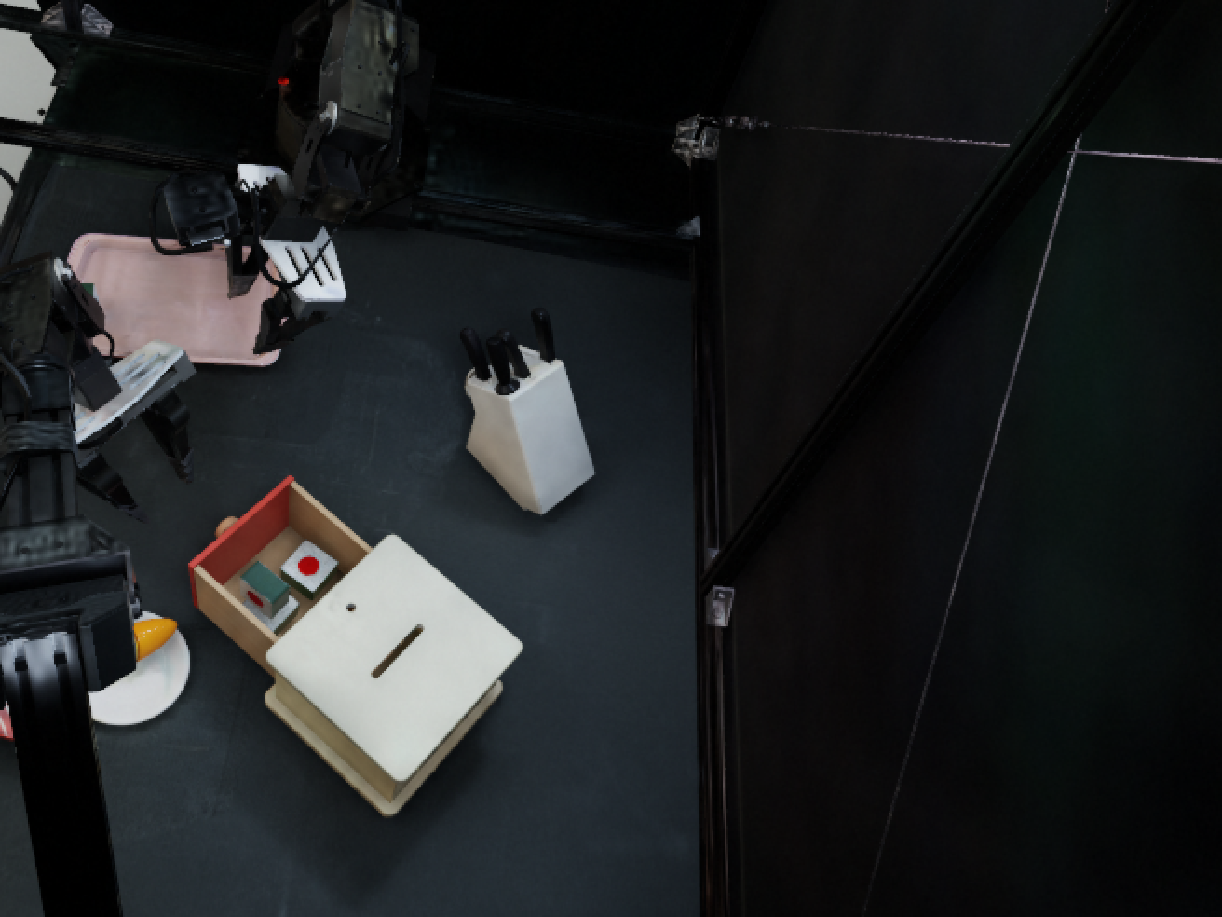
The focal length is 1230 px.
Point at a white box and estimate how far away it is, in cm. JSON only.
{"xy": [414, 671], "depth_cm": 98.5}
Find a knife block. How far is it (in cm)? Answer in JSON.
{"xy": [524, 427], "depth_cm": 113.0}
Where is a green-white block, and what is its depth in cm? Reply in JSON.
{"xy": [261, 582], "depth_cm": 103.6}
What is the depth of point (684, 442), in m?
1.28
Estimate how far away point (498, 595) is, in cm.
115.2
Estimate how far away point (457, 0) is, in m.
1.39
